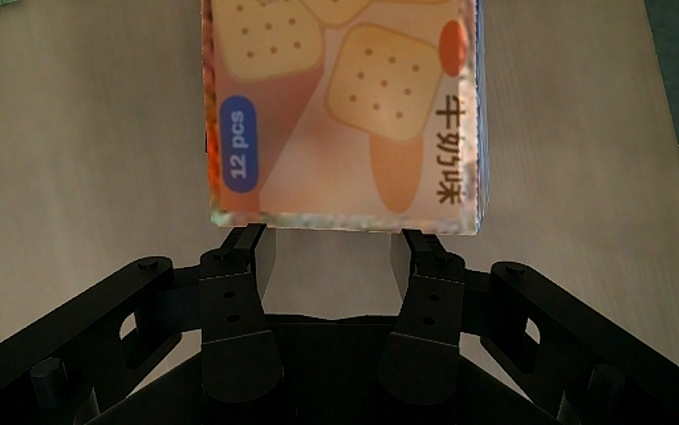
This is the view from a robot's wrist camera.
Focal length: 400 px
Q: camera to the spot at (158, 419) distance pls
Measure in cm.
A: ~6.2 cm.
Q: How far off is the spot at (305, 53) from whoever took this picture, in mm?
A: ~138 mm.
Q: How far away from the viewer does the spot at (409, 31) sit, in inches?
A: ~5.3 in.
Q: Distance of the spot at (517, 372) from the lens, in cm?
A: ~10.1 cm.
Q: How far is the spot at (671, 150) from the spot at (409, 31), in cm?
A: ~18.0 cm.
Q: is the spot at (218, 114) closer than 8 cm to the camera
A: Nope.
